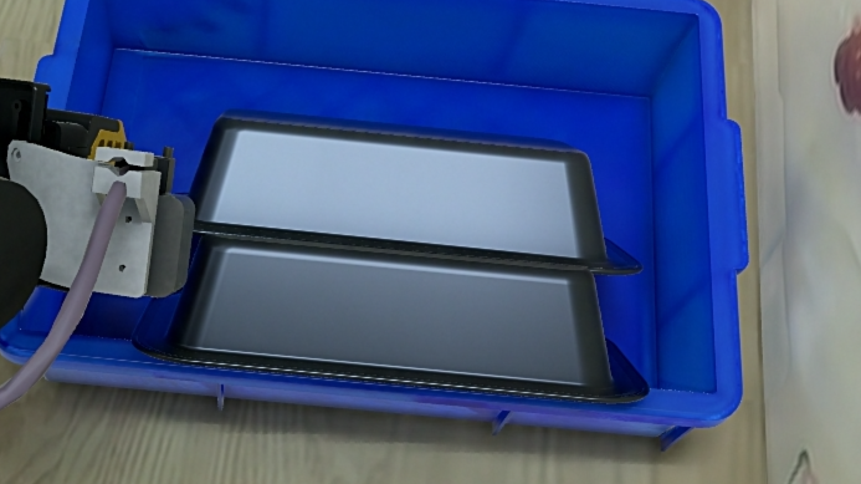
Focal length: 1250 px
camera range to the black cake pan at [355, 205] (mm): 624
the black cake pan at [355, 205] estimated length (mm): 203
